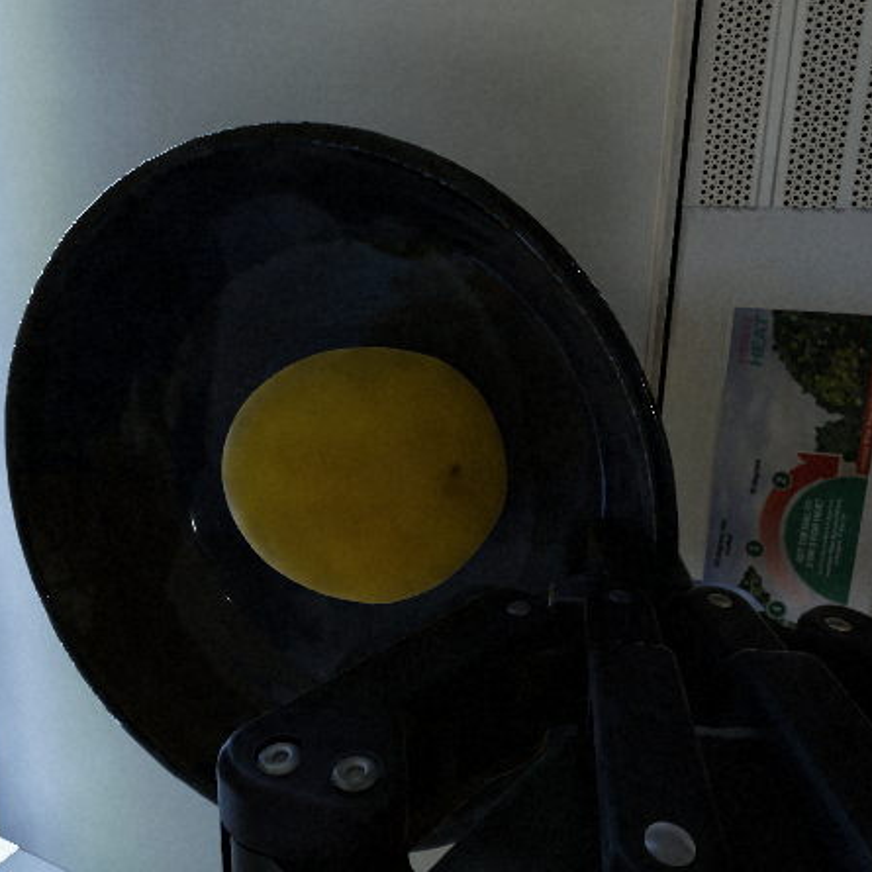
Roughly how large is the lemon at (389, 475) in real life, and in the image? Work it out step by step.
Physical size ≈ 7.2 cm
Endpoints: (221, 475), (507, 475)
Size in pixels = 507 − 221 = 286 px
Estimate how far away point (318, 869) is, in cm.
7.6
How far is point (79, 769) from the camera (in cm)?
37.4
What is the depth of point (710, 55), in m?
0.350
